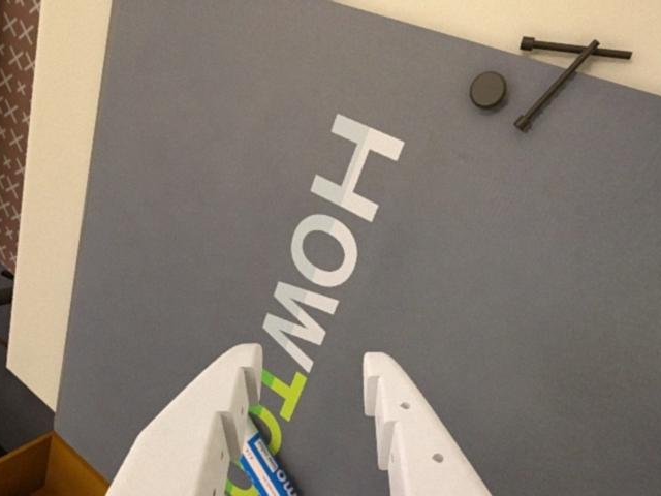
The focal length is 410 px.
depth of the spot at (x=580, y=477) That's 7.3 inches.
How far are the black screw at (x=536, y=107) and the small black round cap at (x=483, y=90) from each other? The distance is about 0.9 inches.
depth from camera for the black screw at (x=536, y=107) Roughly 6.5 inches.
depth of the small black round cap at (x=483, y=90) I'd estimate 6.8 inches.
Compute the norm of the vector from the spot at (x=360, y=432) to the spot at (x=325, y=351). About 2.0 inches.
The spot at (x=354, y=251) is how far from the camera? Maybe 8.7 inches.
For this photo, is the spot at (x=360, y=432) or the spot at (x=579, y=113) closer to the camera? Pretty sure it's the spot at (x=579, y=113).
